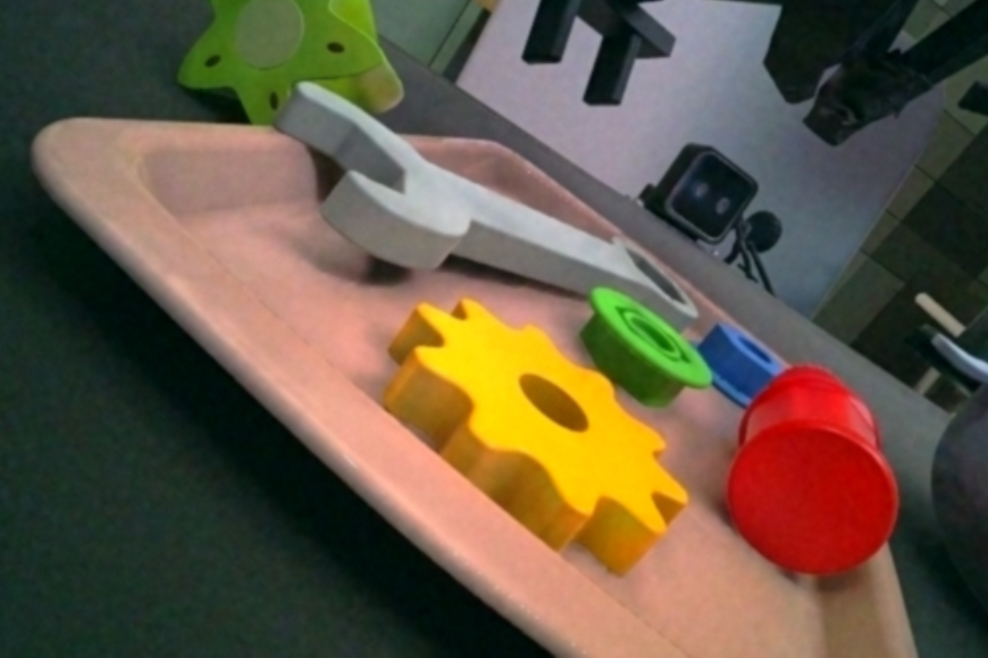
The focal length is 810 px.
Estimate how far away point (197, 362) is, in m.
0.105
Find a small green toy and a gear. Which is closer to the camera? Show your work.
Small green toy: at (649, 378), depth ≈ 17.9 cm
Gear: at (513, 435), depth ≈ 11.2 cm
Comparison: 11.2 < 17.9
Answer: gear
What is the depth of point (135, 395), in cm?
9.3
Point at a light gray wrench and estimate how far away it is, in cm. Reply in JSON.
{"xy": [424, 224], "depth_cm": 14.1}
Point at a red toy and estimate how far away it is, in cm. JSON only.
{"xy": [787, 490], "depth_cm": 15.3}
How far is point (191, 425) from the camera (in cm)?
9.4
